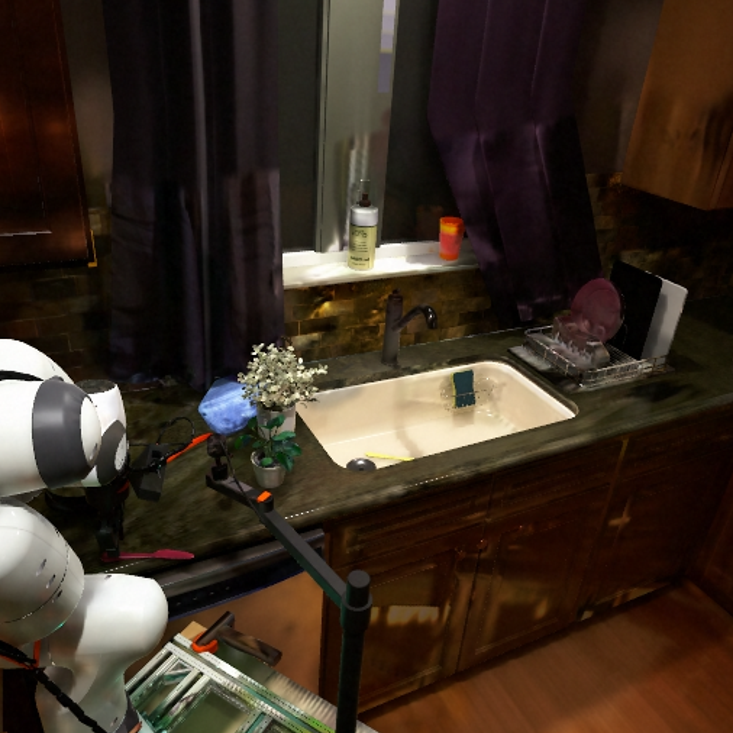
From the lens, the pink plastic knife at (165,554) is about 1.25 m away.
distance from the soap bottle at (367,241) to the dish rack at (609,367) is roughly 0.81 m
Between the green plant at (274,467) and the soap bottle at (367,241), the one lying at greater depth is the soap bottle.
The pink plastic knife at (165,554) and the spot at (106,193) sit about 0.84 m from each other.
The camera is separated from the spot at (290,716) by 1.10 m.
